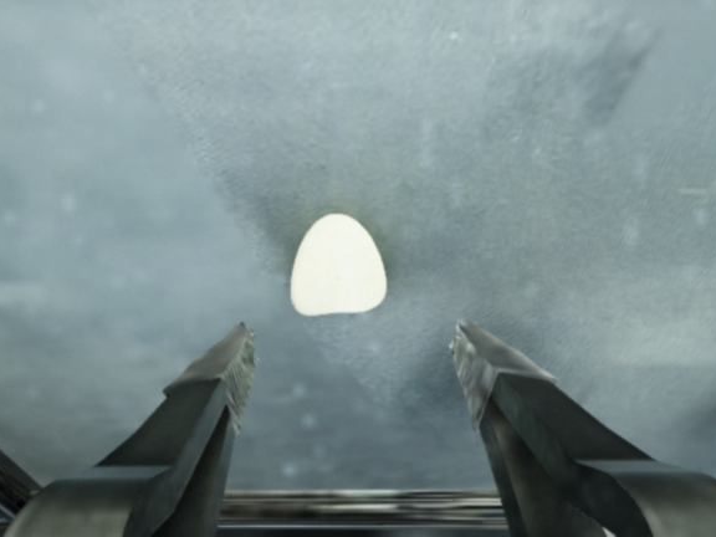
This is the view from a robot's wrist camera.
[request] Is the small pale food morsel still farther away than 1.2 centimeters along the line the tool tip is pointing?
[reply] yes
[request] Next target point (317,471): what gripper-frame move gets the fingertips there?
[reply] left by 1.7 centimeters; down by 17.5 centimeters; forward by 6.9 centimeters
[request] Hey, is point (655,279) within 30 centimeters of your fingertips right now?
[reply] yes
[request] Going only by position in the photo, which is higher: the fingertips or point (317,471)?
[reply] the fingertips
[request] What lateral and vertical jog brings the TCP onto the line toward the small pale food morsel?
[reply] left by 0.7 centimeters; up by 0.3 centimeters
